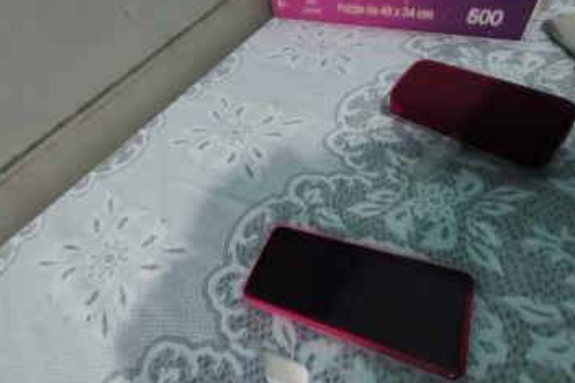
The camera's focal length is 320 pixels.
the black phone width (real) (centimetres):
8
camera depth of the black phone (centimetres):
25
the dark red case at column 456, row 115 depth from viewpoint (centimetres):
32
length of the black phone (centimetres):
17
